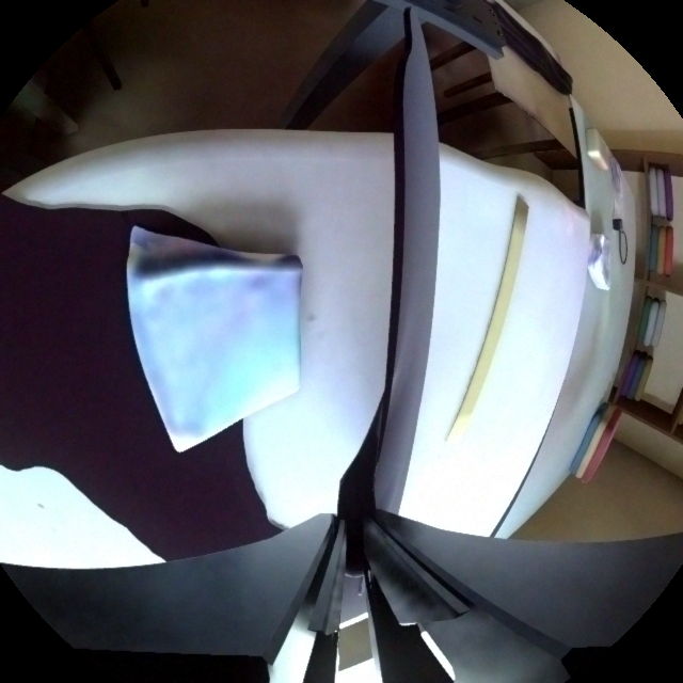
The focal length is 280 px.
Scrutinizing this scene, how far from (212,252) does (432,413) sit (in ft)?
0.747

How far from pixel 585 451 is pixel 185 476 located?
50.38 inches

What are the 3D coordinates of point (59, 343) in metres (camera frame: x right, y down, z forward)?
(-0.163, 0.001, 0.103)

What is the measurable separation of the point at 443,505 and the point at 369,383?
278mm

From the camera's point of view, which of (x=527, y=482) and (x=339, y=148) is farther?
(x=527, y=482)

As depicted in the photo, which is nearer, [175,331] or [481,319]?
[175,331]

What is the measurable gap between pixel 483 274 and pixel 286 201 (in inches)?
7.18

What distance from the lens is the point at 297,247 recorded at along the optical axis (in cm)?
15.4

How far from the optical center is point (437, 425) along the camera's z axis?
26.2 cm

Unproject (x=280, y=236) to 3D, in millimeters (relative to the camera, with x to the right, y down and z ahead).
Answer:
(-35, -59, 148)

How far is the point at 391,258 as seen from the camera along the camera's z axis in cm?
18.2

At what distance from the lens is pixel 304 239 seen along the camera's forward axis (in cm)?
15.4

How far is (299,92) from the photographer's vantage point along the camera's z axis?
0.319 m

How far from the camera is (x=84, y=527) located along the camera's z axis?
0.132 meters

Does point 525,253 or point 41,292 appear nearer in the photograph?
point 41,292

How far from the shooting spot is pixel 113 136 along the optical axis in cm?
55.2

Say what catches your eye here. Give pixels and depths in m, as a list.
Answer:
- tan block [602, 163]: 0.322 m
- rectangular furniture [558, 121]: 0.505 m
- yellow ruler [504, 301]: 0.247 m

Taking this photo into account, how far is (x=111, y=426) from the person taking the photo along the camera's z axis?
130 mm
